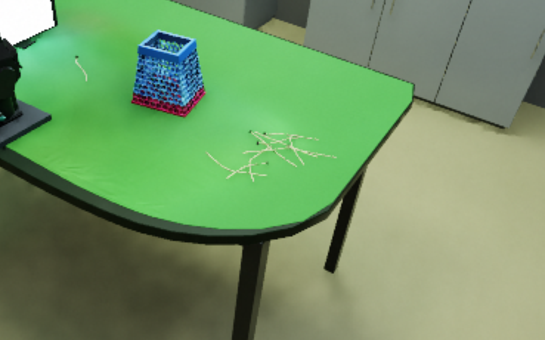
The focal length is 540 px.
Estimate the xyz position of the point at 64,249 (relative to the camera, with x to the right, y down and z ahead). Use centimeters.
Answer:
(-73.0, 28.0, 187.3)

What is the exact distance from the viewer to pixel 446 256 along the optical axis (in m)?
2.08

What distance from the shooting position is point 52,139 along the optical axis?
112.6 cm

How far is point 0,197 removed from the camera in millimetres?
2039

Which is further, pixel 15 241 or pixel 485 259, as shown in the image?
pixel 485 259

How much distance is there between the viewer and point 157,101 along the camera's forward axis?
4.220ft

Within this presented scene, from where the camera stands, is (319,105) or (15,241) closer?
(319,105)

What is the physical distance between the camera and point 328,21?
3.02 metres

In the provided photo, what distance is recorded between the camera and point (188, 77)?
123.2 centimetres

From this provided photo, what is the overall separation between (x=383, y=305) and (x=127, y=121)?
1.11m

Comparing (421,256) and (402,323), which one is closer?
(402,323)

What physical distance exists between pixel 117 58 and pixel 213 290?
816 mm

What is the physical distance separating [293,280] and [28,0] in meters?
1.17

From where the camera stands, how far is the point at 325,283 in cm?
189.7

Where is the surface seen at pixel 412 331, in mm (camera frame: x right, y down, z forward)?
(465, 539, 1773)

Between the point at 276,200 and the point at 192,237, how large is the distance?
0.19 m

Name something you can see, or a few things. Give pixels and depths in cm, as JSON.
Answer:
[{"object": "basket", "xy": [154, 98], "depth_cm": 129.5}]

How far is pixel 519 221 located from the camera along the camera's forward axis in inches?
90.89
